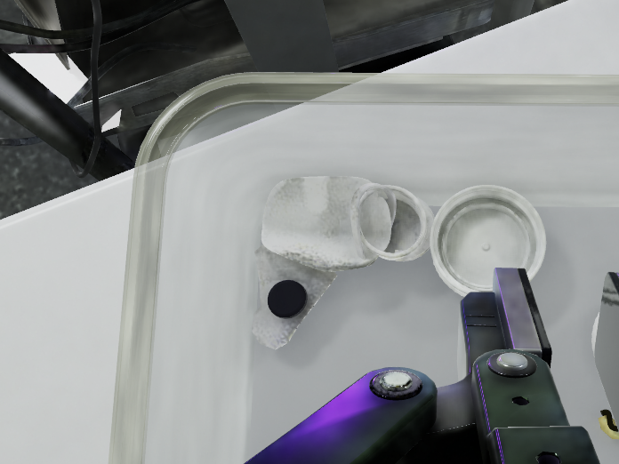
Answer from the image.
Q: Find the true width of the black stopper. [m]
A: 0.011 m
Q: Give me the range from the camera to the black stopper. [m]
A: 0.222 m
